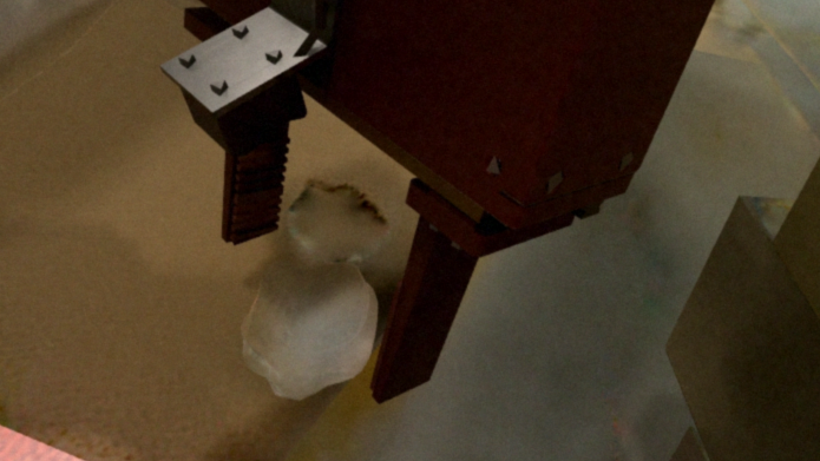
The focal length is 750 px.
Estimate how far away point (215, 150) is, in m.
0.372
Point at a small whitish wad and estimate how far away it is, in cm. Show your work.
Pixel: (325, 328)
Opposite edges: (242, 330), (376, 330)
Apparent size = 376 - 242 = 134 px
Physical size ≈ 4.7 cm
Depth = focal length × physical size / apparent size = 750 × 4.7 / 134 = 26.3 cm
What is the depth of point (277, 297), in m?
0.259
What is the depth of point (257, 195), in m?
0.276
